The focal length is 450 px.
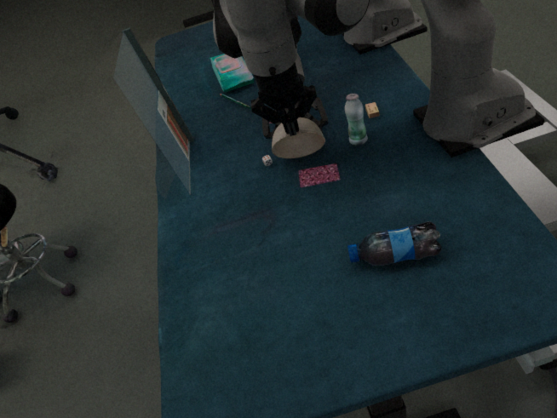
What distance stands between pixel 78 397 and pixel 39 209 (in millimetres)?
1155

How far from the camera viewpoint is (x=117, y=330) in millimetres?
1708

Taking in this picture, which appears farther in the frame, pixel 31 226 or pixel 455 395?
pixel 31 226

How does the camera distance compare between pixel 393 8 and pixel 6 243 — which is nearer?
pixel 393 8

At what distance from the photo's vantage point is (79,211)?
2.263 metres

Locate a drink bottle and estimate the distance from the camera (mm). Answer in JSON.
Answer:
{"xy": [416, 248], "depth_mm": 716}

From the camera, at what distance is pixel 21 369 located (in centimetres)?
169.3

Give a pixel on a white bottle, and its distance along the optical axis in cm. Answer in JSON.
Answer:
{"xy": [358, 121], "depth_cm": 95.3}

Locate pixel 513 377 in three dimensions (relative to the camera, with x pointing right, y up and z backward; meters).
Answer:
(0.672, -0.481, -1.255)

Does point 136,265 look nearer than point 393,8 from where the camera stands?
No

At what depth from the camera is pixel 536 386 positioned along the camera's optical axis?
122.6 cm

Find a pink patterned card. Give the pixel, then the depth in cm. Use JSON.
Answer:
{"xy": [306, 174], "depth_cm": 96.4}

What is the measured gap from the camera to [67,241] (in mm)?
2129

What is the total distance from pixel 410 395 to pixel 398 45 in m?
2.050

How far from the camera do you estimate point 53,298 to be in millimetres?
1901

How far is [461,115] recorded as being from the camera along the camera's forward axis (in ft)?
2.837

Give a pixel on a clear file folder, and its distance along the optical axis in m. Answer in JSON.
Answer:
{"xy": [153, 143], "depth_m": 1.005}

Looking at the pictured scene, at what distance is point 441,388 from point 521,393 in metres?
0.212

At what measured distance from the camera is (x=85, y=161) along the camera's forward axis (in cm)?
256.5

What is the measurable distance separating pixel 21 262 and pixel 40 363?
0.414 m

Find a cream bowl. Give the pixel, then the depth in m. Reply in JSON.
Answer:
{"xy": [309, 144], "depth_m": 1.003}

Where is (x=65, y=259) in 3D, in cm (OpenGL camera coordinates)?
(-95.3, -22.5, -204.8)
